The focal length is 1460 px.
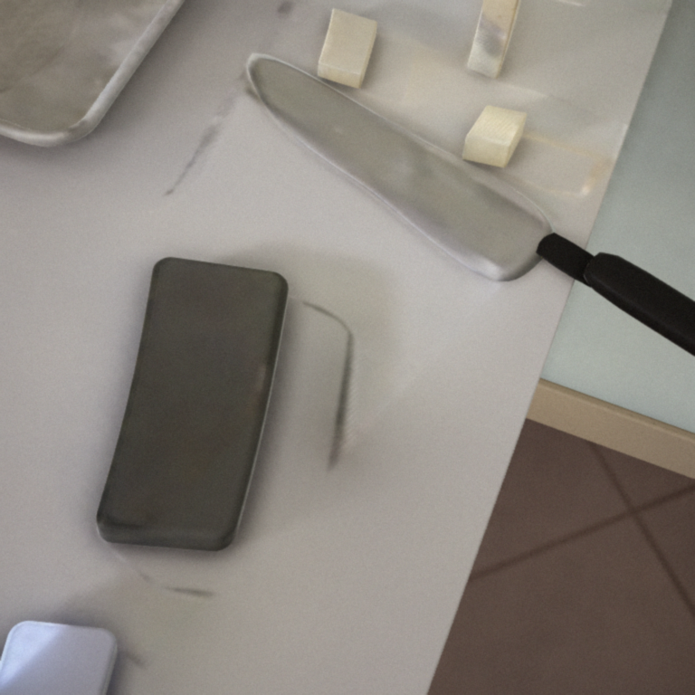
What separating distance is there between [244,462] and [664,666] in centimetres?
91.1

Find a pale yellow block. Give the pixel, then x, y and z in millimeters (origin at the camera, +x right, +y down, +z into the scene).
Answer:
(488,28), at (80, -182, 832)

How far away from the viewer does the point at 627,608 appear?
1.509 meters

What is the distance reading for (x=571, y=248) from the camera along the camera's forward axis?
79.6 cm

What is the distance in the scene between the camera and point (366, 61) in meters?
0.845

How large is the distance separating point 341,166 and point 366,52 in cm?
8.0

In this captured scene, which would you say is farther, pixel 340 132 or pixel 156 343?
pixel 340 132

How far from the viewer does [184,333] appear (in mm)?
728

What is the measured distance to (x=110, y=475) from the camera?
0.683 metres

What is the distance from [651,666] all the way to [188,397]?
0.910 metres

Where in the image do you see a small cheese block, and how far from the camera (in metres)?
[356, 52], 0.847 metres

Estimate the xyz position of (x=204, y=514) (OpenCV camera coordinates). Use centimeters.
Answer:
(-6.6, 7.7, 67.6)

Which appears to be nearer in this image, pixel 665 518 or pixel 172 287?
pixel 172 287

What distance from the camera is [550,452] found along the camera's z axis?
1600 mm

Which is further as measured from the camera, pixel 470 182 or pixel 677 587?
pixel 677 587

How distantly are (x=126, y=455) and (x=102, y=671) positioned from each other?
0.347 ft

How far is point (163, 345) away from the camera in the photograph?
723 millimetres

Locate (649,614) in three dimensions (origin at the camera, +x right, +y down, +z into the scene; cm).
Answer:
(31.2, 27.7, 150.7)

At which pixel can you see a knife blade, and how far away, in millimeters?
(509,225), 802 millimeters

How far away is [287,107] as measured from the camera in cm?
83.4
